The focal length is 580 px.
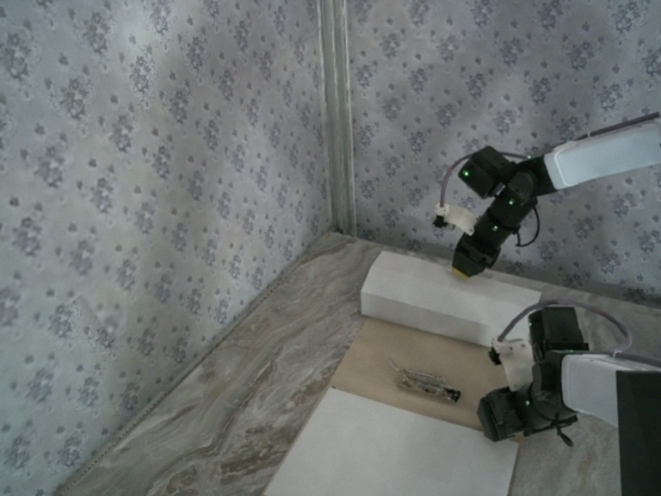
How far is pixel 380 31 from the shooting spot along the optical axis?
3.709ft

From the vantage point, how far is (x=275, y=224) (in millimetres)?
1176

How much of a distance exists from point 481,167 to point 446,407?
1.249ft

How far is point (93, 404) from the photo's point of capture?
84.1 cm

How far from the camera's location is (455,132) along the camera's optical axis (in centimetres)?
116.1

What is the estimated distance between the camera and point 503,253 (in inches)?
48.93

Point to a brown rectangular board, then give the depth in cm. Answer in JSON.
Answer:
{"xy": [366, 369], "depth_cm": 96.8}

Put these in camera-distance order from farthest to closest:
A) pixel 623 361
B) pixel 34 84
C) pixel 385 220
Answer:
pixel 385 220 → pixel 34 84 → pixel 623 361

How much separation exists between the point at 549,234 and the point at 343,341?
0.480 meters

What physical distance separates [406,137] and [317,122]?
19.3cm

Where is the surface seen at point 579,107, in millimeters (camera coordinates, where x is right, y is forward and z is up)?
(440, 1025, 248)

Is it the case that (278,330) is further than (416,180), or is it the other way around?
(416,180)

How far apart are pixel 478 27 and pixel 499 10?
0.045 m

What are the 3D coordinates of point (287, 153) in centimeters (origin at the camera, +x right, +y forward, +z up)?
(-8.7, 115.8, 18.8)

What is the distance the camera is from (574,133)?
3.450 feet

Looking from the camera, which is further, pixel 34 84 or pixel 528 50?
pixel 528 50

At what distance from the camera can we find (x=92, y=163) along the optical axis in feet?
2.465

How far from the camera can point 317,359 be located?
998mm
